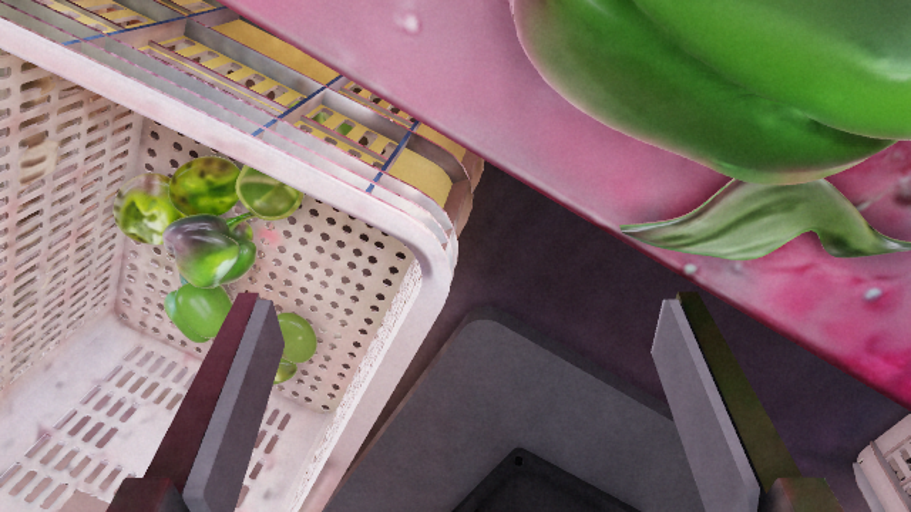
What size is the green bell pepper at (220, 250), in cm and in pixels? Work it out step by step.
Actual size ≈ 9.2 cm
Edges: (166, 252), (256, 249)
Size in the image = √((256 - 166)² + (252 - 249)²) = 90 px
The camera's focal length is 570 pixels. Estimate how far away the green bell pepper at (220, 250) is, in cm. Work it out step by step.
Depth = focal length × actual size / size in the image = 570 × 9.2 / 90 = 58.3 cm
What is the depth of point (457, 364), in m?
0.656
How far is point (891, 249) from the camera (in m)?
0.181
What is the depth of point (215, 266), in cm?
60.2
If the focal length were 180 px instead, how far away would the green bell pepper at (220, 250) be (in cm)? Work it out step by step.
Depth = focal length × actual size / size in the image = 180 × 9.2 / 90 = 18.4 cm
